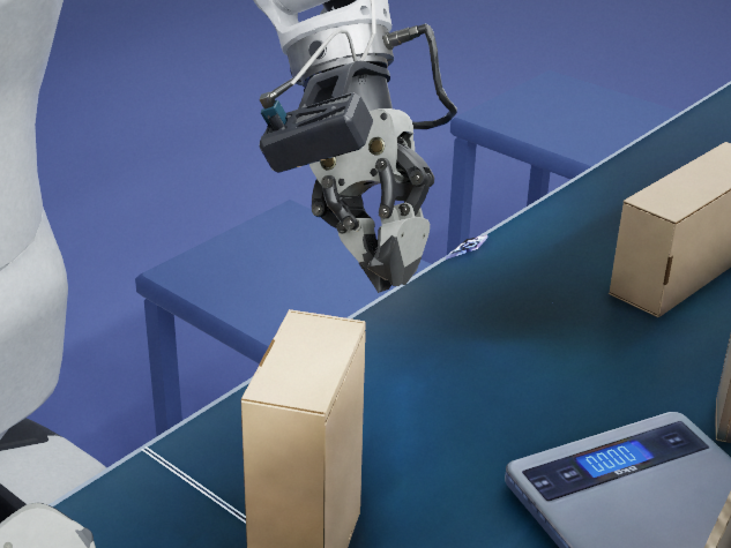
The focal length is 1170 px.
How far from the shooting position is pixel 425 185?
82.4cm

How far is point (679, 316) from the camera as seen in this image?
1.179 metres

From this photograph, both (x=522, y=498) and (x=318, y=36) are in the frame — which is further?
(x=522, y=498)

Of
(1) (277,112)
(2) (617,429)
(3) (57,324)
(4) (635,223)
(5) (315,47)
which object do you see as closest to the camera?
(1) (277,112)

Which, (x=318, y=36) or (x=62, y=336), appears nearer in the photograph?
(x=318, y=36)

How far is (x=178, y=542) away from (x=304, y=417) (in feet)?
0.716

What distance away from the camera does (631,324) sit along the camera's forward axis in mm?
1165

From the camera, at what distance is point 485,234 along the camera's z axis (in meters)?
1.308

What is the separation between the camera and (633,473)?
3.107 feet

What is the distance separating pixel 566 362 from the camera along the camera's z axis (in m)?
1.108

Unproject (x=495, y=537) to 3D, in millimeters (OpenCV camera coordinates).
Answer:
(101, 204, 913)

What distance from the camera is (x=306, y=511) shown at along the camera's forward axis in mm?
788

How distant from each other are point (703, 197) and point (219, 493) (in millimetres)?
557

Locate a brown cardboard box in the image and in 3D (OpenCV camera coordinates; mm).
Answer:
(316, 466), at (-32, 126, 765)

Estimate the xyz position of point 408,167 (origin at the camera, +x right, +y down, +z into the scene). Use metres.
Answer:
(0.030, -0.074, 0.820)

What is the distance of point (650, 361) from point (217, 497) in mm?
435

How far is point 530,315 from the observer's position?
1.175m

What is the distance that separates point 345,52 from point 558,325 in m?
0.449
